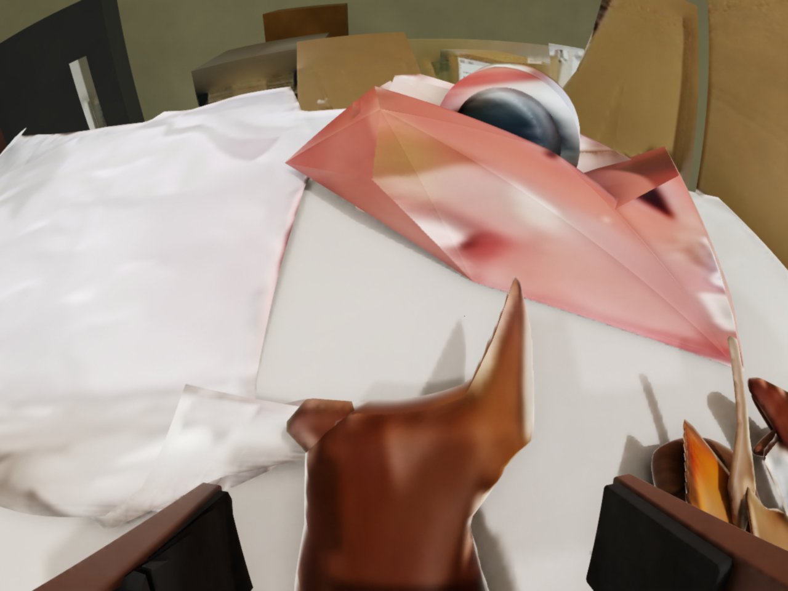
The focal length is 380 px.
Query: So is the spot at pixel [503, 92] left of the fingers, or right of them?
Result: right
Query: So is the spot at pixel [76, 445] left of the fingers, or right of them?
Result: left
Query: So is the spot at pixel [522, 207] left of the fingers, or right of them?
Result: right
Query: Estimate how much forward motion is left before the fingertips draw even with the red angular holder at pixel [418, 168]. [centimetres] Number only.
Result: 10.7
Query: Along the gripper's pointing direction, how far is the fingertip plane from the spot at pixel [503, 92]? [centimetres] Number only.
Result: 9.8
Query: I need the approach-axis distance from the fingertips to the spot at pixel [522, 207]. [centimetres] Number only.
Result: 9.8
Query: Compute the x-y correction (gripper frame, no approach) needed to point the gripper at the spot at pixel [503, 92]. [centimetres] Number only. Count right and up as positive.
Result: 5.1, 16.3
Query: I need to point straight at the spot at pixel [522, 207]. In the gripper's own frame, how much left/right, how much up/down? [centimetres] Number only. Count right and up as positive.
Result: 5.4, 9.9
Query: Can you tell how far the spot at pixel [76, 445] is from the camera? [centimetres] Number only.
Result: 11.3
